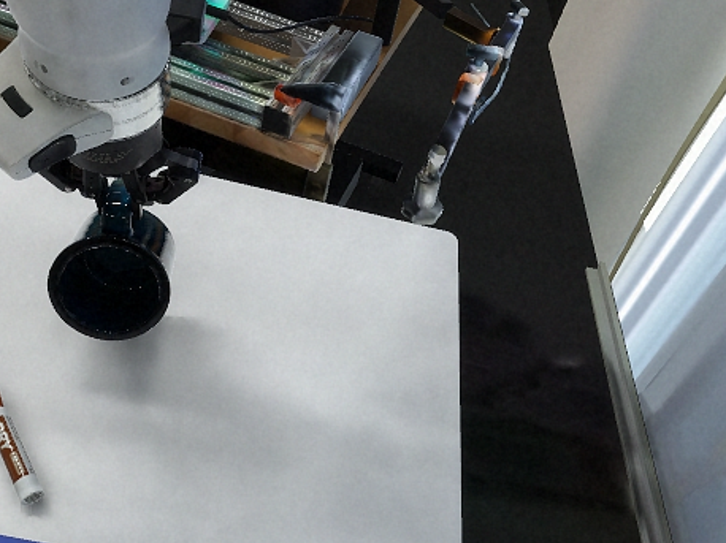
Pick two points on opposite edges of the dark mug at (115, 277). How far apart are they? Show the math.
Physical size ≈ 12.9 cm
Endpoints: (77, 330), (159, 219)
Apparent size = sqrt((159 - 77)^2 + (330 - 219)^2) = 138 px
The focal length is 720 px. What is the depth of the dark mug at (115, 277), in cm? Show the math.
Depth = focal length * physical size / apparent size = 720 * 12.9 / 138 = 67.3 cm
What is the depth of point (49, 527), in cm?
57.5
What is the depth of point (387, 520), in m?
0.645
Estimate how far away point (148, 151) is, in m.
0.522
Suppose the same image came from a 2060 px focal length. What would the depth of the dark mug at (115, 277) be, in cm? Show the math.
Depth = focal length * physical size / apparent size = 2060 * 12.9 / 138 = 192.6 cm
